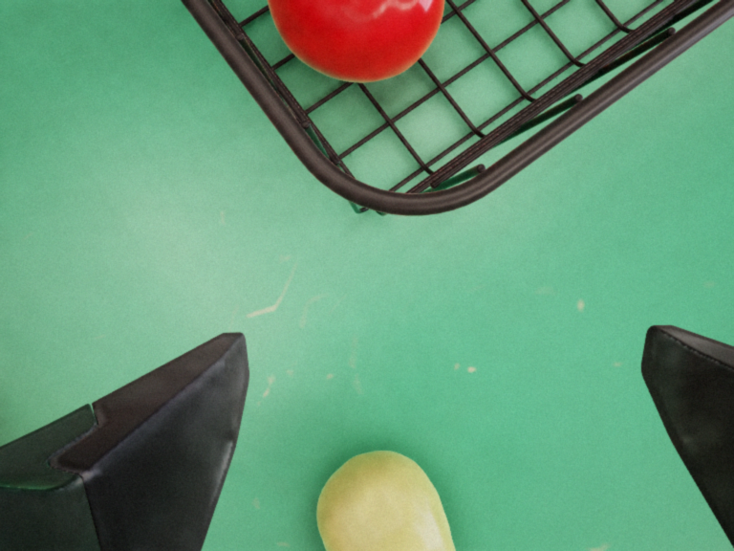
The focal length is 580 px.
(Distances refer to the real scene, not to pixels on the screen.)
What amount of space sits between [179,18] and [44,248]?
117 mm

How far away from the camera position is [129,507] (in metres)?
0.067

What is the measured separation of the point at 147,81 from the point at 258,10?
5.9cm

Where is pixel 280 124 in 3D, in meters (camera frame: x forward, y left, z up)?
(0.126, 0.019, 0.033)

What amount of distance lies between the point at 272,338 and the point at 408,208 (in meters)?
0.133

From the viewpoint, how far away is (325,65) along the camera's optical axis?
0.219 metres

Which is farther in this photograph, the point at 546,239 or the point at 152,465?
the point at 546,239

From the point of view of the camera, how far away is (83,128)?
0.252 metres

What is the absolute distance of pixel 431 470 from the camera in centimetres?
23.6

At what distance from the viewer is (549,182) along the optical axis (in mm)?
255

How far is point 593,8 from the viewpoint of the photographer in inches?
10.56

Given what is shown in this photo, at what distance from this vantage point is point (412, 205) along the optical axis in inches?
4.87

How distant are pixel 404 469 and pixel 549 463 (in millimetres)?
71

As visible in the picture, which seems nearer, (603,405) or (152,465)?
(152,465)

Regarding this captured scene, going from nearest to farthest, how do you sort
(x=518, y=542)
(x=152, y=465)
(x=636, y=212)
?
(x=152, y=465) < (x=518, y=542) < (x=636, y=212)

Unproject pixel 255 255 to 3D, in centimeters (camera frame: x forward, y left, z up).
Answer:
(24.6, 4.7, 0.8)

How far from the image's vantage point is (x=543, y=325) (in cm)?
24.6
